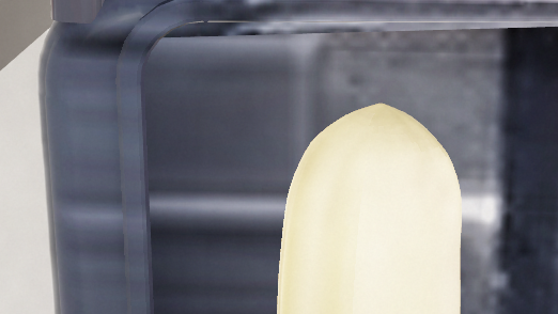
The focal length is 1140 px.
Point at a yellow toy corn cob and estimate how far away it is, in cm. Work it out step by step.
Position in the image: (390, 294)
Endpoints: (278, 283), (459, 286)
Size in the image = √((459 − 278)² + (286 − 283)²) = 181 px
Physical size ≈ 3.0 cm
Distance = focal length × physical size ÷ size in the image = 1140 × 3.0 ÷ 181 = 18.9 cm
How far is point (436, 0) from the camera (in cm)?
17.8
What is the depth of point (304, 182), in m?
0.18
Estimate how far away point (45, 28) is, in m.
0.75
